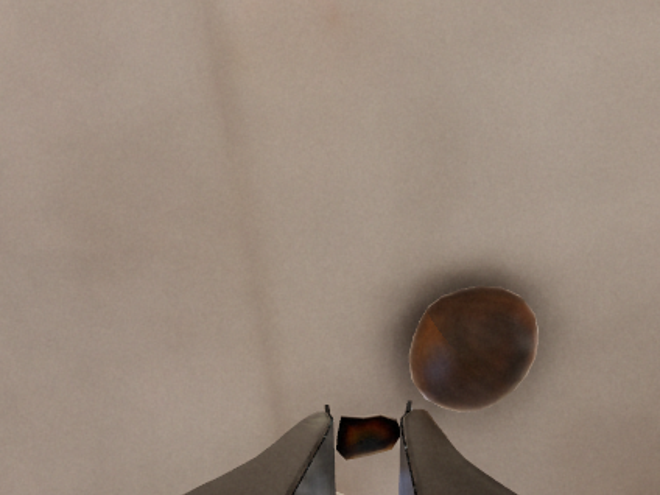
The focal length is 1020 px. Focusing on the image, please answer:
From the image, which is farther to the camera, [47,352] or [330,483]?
[47,352]

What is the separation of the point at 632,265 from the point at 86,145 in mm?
119

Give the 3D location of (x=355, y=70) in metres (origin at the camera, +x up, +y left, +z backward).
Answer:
(0.036, -0.005, -0.204)

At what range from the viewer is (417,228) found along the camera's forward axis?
217 millimetres

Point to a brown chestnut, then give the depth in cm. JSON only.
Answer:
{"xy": [484, 333], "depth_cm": 20.7}

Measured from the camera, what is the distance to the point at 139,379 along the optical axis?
0.227 metres

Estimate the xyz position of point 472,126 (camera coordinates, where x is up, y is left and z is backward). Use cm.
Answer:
(2.5, -3.0, -20.9)

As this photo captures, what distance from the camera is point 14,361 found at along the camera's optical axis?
0.225 m

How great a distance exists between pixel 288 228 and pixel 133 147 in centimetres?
3.6

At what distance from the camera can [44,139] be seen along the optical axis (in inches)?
8.17

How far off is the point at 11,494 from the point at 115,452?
0.083 ft

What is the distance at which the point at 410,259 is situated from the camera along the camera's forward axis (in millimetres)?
219

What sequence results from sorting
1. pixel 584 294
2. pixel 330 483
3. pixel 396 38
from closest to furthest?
pixel 330 483 → pixel 396 38 → pixel 584 294

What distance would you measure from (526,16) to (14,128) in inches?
4.14

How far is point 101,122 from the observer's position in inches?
8.14

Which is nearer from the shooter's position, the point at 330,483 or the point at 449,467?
the point at 449,467

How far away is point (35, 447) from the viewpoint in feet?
0.761

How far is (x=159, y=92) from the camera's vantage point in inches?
8.07

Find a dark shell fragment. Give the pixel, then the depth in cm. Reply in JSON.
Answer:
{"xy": [357, 442], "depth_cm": 18.7}
